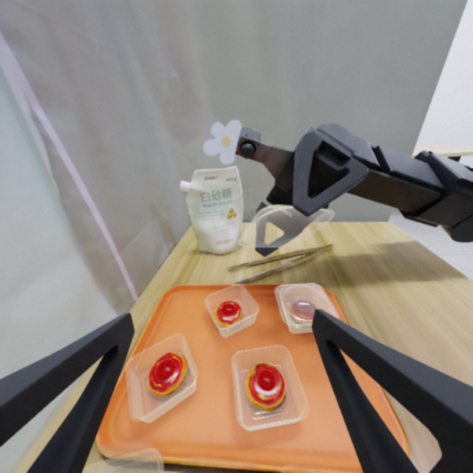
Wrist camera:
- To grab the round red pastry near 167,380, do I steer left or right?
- left
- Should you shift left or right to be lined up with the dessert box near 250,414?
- right
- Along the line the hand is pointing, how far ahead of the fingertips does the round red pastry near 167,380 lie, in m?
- ~0.060 meters
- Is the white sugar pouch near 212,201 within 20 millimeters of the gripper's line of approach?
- nope
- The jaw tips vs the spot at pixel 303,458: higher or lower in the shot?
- higher
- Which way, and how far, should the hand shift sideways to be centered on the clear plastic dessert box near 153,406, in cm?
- left 8.2 centimeters
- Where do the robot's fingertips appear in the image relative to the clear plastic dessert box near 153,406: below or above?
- above
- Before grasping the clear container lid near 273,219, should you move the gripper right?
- yep
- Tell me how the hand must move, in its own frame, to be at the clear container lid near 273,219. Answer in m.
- right 0.050 meters / up 0.026 meters / forward 0.108 meters
